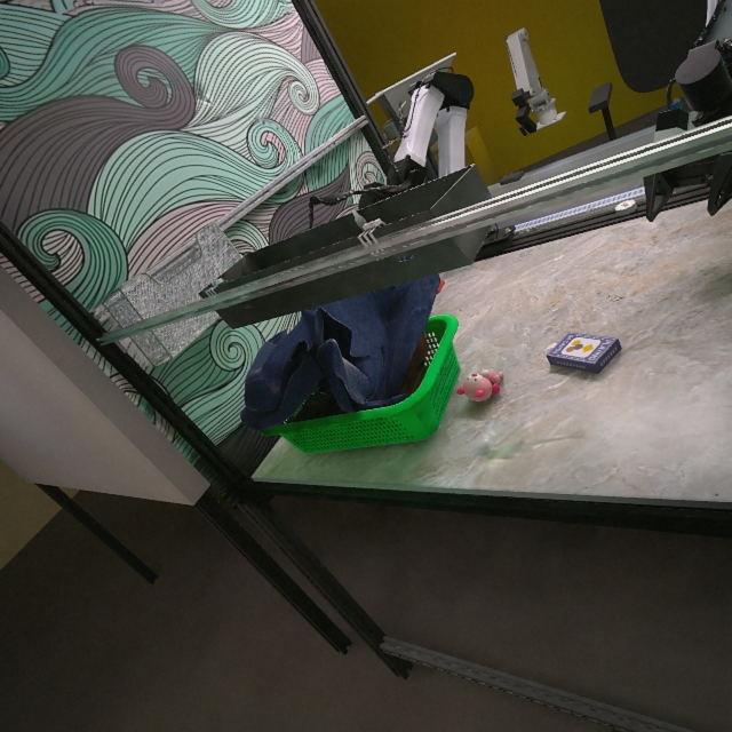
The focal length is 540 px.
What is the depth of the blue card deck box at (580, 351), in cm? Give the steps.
Physical span ≈ 9.2 cm
Edge pixels: (553, 348), (613, 356)
Apparent span = √((613 − 553)² + (356 − 348)²) = 61 px
Depth = focal length × physical span / apparent span = 540 × 9.2 / 61 = 81.4 cm
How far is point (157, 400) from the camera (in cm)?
100.7
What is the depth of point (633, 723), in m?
0.966
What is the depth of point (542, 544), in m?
1.520
